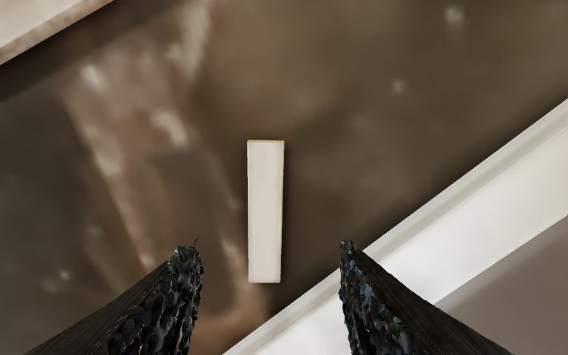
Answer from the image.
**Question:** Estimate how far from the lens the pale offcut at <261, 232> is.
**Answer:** 162 millimeters

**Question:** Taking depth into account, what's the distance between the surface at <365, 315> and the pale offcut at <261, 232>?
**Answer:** 96 millimeters

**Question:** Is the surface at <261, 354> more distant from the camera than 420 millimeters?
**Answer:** No

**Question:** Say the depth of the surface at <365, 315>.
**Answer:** 72 millimeters

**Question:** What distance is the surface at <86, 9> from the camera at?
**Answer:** 128 millimeters

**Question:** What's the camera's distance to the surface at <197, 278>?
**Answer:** 96 millimeters

